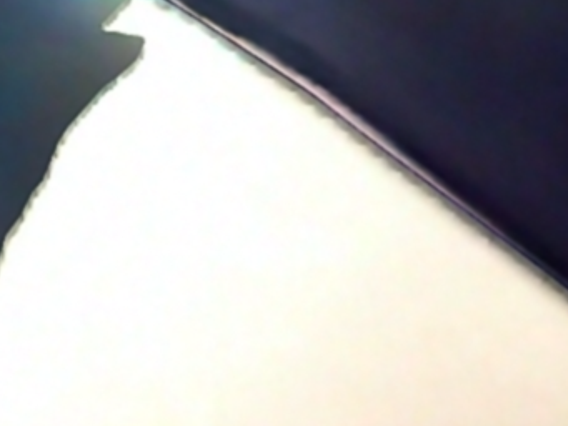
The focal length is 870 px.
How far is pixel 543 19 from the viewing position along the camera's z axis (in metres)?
0.385

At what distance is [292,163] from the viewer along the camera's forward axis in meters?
0.280

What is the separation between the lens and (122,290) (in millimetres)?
224

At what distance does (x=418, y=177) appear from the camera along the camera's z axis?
0.963ft

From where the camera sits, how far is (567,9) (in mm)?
398

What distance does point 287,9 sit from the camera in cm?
32.5

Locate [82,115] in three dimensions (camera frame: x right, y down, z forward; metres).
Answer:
(-0.062, -0.030, 0.261)

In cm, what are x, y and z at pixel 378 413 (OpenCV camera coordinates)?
(2.4, 5.2, 22.7)

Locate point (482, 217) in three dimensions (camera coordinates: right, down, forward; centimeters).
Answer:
(6.3, 0.2, 28.9)

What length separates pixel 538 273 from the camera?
0.938 feet

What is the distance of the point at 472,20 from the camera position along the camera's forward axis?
1.193 ft

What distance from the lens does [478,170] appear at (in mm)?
301
